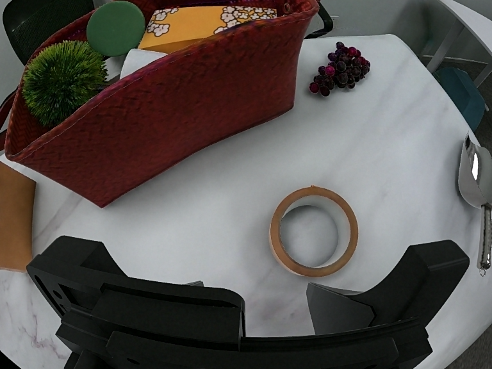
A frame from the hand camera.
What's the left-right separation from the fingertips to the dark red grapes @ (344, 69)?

Roughly 13.8 centimeters right.

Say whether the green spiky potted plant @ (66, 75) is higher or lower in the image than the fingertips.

In the image, the green spiky potted plant @ (66, 75) appears higher than the fingertips.

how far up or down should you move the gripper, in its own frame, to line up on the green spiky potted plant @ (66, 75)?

It's 16.6 centimeters up in the gripper's frame.

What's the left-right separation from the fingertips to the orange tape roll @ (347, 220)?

Roughly 9.7 centimeters right.

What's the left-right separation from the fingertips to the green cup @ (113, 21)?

Roughly 17.7 centimeters left.

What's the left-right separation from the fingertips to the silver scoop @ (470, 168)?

Roughly 31.0 centimeters right.

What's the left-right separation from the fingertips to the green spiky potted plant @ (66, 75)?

Roughly 21.3 centimeters left.

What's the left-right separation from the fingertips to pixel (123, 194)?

Roughly 18.4 centimeters left.

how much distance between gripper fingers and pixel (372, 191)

roughly 21.3 centimeters

